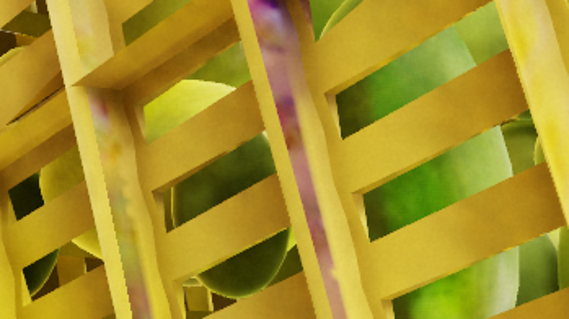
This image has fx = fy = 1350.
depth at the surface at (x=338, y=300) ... 18.3 cm
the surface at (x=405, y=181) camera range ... 20.0 cm
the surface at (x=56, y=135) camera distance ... 23.9 cm
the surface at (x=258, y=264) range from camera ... 22.0 cm
